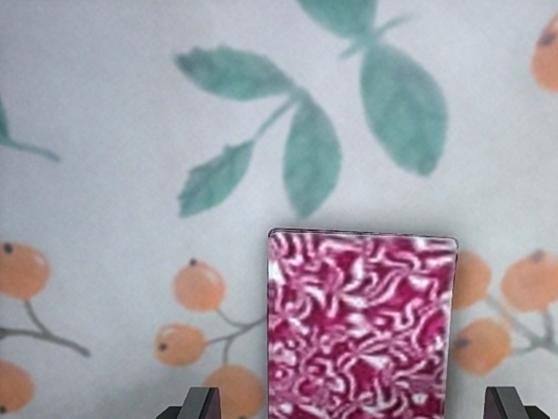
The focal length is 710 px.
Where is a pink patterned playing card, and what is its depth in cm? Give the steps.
Pixel: (351, 395)
Endpoints: (269, 353), (447, 359)
Size in the image = √((447 - 269)² + (359 - 353)²) = 178 px
True size ≈ 5.6 cm
Distance from the camera = focal length × true size / size in the image = 710 × 5.6 / 178 = 22.3 cm
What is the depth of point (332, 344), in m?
0.22
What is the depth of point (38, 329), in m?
0.23
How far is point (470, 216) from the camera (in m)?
0.21
